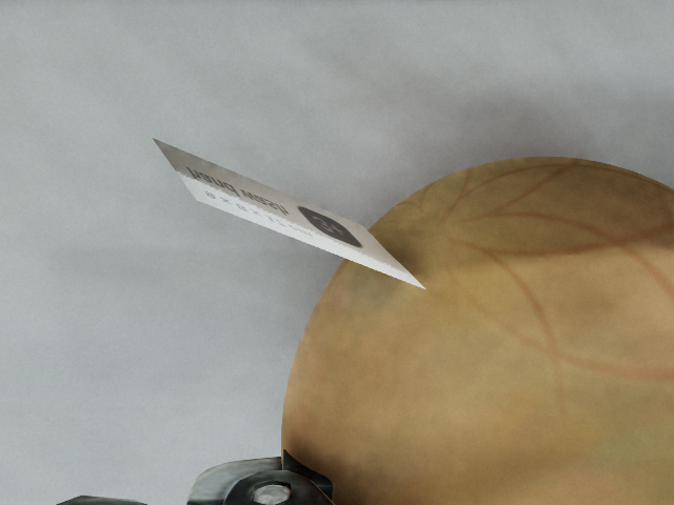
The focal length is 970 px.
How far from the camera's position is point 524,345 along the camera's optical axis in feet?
0.385

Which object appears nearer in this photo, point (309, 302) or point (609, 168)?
point (609, 168)

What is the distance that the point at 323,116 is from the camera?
0.190 meters

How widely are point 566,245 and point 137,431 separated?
0.135 m

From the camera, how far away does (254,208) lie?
0.107 metres

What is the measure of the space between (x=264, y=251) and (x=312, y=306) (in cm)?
1.7

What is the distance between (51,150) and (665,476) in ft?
0.419

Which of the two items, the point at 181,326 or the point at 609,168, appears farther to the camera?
the point at 181,326

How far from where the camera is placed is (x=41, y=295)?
205 millimetres

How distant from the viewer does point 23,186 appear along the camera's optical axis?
192 mm

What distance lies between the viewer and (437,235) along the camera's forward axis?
0.416 feet

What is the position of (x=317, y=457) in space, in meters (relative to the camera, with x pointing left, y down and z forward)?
(0.002, 0.026, 0.124)

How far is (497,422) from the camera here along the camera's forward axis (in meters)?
0.116

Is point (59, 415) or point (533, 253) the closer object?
point (533, 253)

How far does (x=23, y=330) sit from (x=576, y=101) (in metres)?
0.125

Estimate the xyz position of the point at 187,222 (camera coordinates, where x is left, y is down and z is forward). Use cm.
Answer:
(3.0, -0.6, 19.9)

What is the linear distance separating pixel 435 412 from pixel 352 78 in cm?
8.7

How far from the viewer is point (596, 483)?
11.5 cm

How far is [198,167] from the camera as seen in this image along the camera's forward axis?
11.0cm

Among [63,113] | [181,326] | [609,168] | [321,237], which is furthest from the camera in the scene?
[181,326]

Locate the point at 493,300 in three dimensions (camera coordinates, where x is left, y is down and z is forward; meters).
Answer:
(-0.019, 0.006, 0.120)

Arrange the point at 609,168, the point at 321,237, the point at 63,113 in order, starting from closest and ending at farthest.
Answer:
the point at 321,237
the point at 609,168
the point at 63,113
